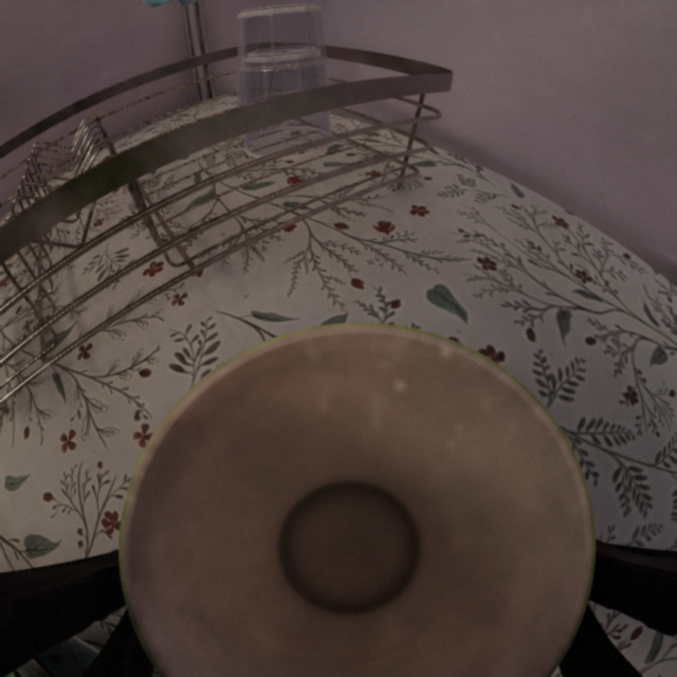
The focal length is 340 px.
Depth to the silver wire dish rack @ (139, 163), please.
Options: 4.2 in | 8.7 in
4.2 in
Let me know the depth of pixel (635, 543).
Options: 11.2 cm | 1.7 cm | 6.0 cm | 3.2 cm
11.2 cm
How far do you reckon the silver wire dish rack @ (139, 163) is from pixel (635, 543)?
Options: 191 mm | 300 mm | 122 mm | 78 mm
300 mm
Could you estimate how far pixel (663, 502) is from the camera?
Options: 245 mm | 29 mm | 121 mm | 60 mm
121 mm
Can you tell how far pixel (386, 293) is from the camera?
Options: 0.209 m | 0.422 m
0.209 m
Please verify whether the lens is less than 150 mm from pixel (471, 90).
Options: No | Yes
No
